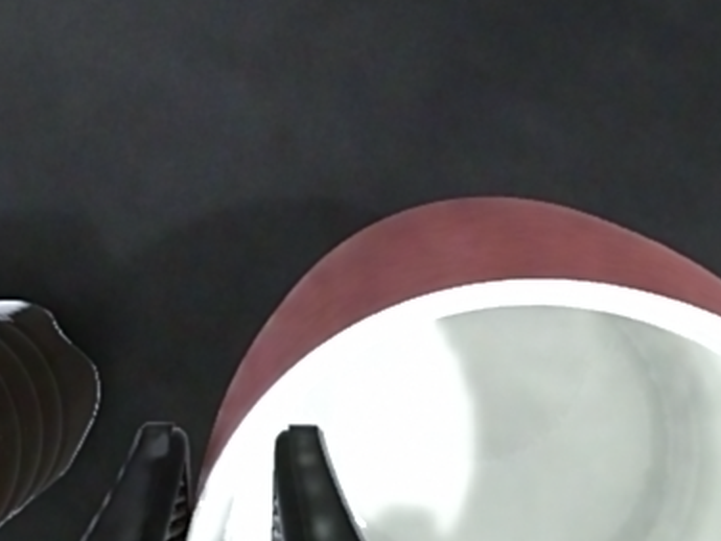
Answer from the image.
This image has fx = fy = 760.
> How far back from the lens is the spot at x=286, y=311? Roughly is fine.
11 centimeters
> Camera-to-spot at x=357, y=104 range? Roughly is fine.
24 centimeters
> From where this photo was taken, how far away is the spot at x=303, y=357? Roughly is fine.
8 centimeters
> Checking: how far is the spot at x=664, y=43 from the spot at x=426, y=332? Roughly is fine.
13 centimeters
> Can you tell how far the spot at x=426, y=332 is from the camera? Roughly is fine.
16 centimeters
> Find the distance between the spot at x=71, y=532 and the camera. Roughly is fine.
26 centimeters
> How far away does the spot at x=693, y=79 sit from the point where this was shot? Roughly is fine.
24 centimeters
